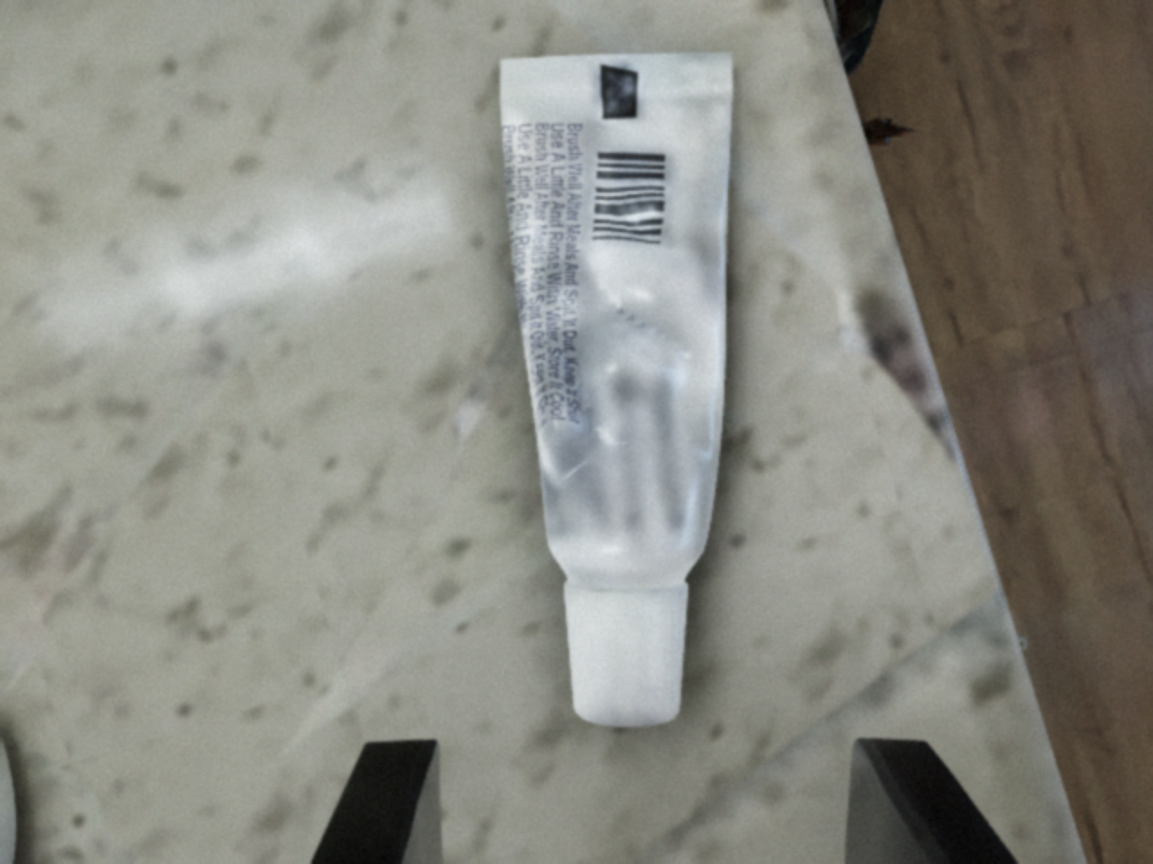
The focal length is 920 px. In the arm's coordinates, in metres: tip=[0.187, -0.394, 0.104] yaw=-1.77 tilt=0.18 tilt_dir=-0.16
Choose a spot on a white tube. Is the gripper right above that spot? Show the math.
White tube: at (579, 211)
Where the gripper would land: (625, 715)
Gap right in the picture ≈ -0.006 m
Gap up in the picture ≈ 0.073 m
Picture right, in the arm's axes = (cos(yaw), sin(yaw)) = (cos(-1.77), sin(-1.77)) = (-0.198, -0.980)
Picture up, in the arm's axes = (-sin(yaw), cos(yaw)) = (0.980, -0.198)
Move = gap right × picture right + gap up × picture up = -0.006 × (-0.198, -0.980) + 0.073 × (0.980, -0.198) = (0.073, -0.009) m
New position = tip + move = (0.187, -0.394) + (0.073, -0.009) = (0.260, -0.403) m
Distance to move = √(0.073² + (-0.009)²) = 0.074 m
Lined up (within 0.02 m)? 0.074 ≥ 0.02, so no
